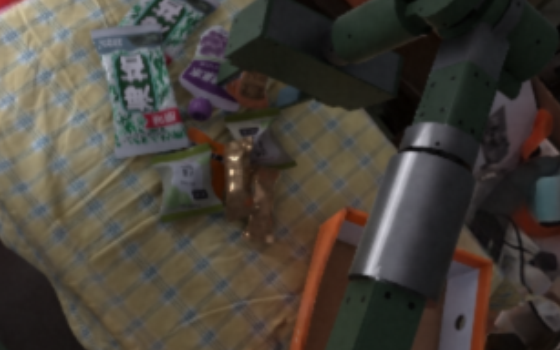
Q: How far does the green white packet at (x=186, y=168) lie from the point of view of this shot?
A: 62.3 centimeters.
Q: Give the depth of the gold snack packet at (x=236, y=150) relative to the camera.
A: 66.0 centimeters.
Q: depth from camera for the green seaweed packet at (x=152, y=110)
A: 65.1 centimeters.
Q: what depth is the surface at (x=427, y=259) at
A: 37.6 centimeters.
Q: Estimate the distance between the camera and the surface at (x=192, y=179).
A: 62.1 centimeters.
Q: From the camera's point of view, is the surface at (x=469, y=316) or the surface at (x=378, y=247) farther away?
A: The surface at (x=469, y=316).
